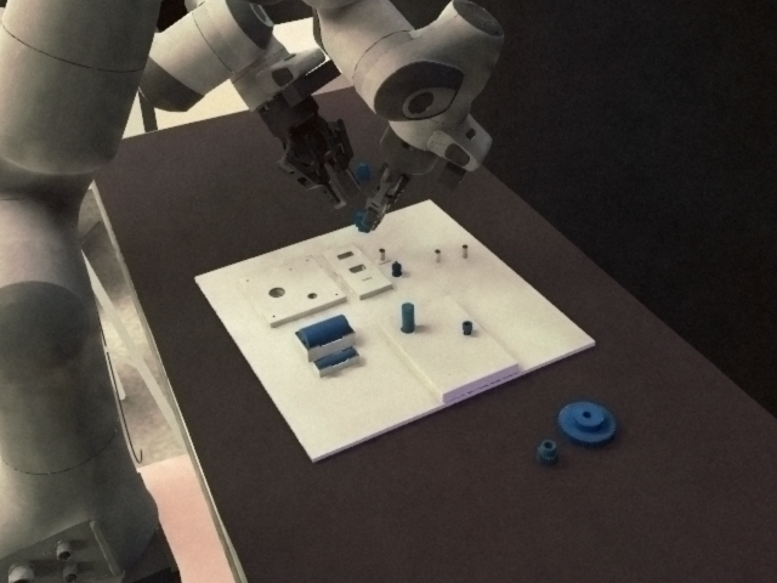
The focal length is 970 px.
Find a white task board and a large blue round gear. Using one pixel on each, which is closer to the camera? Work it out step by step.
White task board: at (432, 271), depth: about 132.4 cm
Large blue round gear: at (586, 423), depth: about 104.6 cm
Compare the depths: 104.6 < 132.4
Closer to the camera: large blue round gear
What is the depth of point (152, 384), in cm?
186.1
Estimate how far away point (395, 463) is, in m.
1.040
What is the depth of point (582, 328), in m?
1.213
